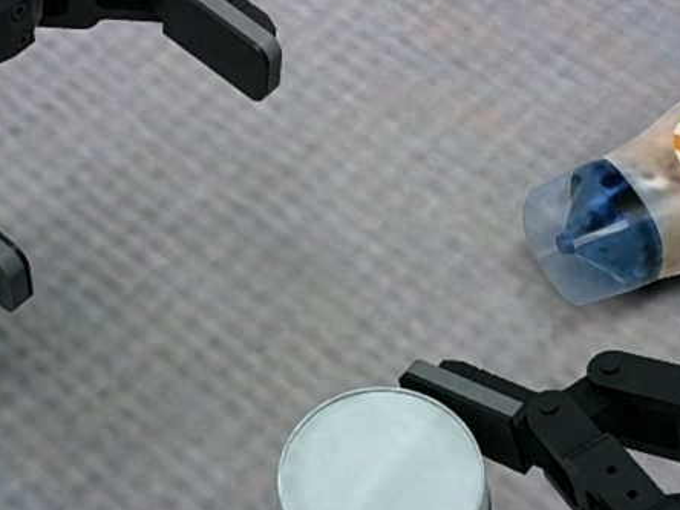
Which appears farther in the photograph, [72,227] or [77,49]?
[77,49]

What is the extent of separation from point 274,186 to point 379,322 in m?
0.07

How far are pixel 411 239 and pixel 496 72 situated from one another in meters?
0.09

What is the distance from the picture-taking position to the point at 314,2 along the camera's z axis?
682 millimetres

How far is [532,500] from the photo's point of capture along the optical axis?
539mm

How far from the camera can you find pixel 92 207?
2.032ft

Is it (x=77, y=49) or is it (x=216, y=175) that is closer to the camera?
(x=216, y=175)

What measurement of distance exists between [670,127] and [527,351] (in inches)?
3.67

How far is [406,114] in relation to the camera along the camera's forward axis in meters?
0.64

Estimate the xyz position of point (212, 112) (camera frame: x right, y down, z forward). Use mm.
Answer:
(-49, -54, 646)

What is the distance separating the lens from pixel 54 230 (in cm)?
61.3

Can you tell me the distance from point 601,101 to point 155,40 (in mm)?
177

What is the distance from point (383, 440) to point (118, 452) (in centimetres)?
15.2

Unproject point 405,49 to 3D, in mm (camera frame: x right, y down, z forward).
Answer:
(26, -81, 664)

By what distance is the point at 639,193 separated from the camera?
56.8 centimetres

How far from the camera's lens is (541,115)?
641 mm

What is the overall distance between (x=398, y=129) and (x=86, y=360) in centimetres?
15.0

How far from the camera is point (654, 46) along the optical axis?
2.169ft

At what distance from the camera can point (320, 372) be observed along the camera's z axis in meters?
0.57

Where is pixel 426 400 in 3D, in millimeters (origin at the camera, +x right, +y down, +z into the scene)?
(22, 38, 435)
